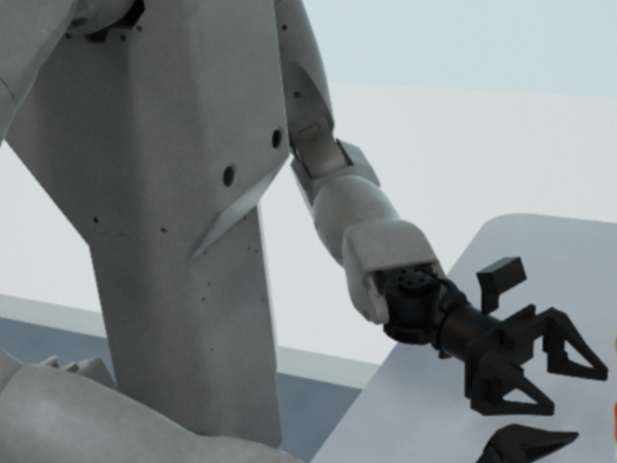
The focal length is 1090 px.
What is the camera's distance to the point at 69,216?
1394mm

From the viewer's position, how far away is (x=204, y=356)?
1.403 m

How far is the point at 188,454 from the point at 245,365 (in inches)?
26.73

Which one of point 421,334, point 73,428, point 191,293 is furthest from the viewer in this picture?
point 191,293

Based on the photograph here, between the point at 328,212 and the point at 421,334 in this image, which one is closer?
the point at 421,334

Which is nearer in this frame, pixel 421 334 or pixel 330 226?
pixel 421 334

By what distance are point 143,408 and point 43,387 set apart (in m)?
0.079

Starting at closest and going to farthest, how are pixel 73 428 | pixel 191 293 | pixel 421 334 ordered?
pixel 73 428 → pixel 421 334 → pixel 191 293

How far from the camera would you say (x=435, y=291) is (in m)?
1.192

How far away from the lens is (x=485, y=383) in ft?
3.557

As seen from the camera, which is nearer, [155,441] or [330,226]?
[155,441]

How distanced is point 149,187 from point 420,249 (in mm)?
331

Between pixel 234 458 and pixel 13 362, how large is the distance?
195 mm

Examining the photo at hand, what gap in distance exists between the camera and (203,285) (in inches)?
54.24

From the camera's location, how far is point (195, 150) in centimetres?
125.0

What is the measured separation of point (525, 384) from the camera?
1053 mm

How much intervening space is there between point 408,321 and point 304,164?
1.416 feet

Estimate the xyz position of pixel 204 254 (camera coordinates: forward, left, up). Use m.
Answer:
(1.371, 0.131, -0.029)

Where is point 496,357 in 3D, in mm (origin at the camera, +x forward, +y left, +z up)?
(1070, -181, -121)

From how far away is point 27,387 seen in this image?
0.831m

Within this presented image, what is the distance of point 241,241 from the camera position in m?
1.449

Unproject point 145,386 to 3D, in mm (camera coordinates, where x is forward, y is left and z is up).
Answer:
(1470, 219, -209)

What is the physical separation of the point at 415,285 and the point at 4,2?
516 mm
